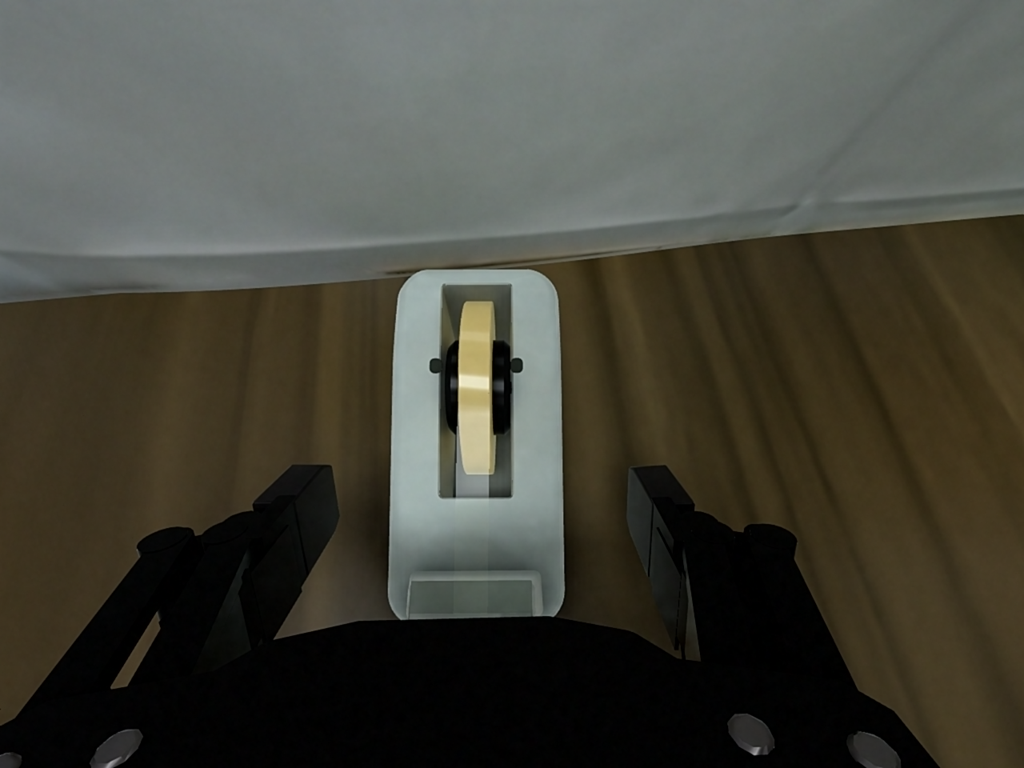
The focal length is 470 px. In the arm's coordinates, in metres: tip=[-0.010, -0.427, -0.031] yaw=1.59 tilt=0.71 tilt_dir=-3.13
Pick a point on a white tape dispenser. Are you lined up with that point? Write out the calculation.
White tape dispenser: pixel (463, 437)
Where the gripper would land if lowered straight down: (484, 497)
Error right in the image ~ -0.006 m
Error up in the image ~ 0.015 m
Image right, in the arm's axes = (cos(yaw), sin(yaw)) = (cos(1.59), sin(1.59)) = (-0.019, 1.000)
Image up, in the arm's axes = (-sin(yaw), cos(yaw)) = (-1.000, -0.019)
Move = error right * image right + error up * image up = -0.006 * (-0.019, 1.000) + 0.015 * (-1.000, -0.019) = (-0.015, -0.006) m
Target = tip + move = (-0.010, -0.427) + (-0.015, -0.006) = (-0.025, -0.433) m
Distance to move = sqrt((-0.015)**2 + (-0.006)**2) = 0.016 m
Lined up (within 0.02 m)? 0.016 < 0.02, so yes
